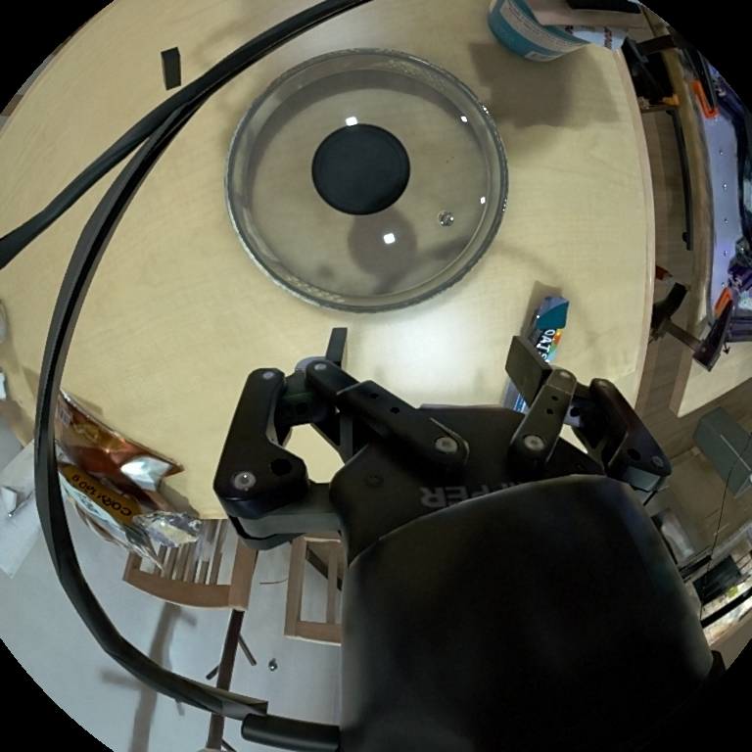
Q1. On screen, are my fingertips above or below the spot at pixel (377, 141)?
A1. below

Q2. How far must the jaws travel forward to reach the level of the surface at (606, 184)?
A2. ~10 cm

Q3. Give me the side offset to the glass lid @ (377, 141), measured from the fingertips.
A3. left: 3 cm

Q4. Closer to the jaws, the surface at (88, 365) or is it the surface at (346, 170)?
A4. the surface at (346, 170)

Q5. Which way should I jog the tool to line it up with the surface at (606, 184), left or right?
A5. right

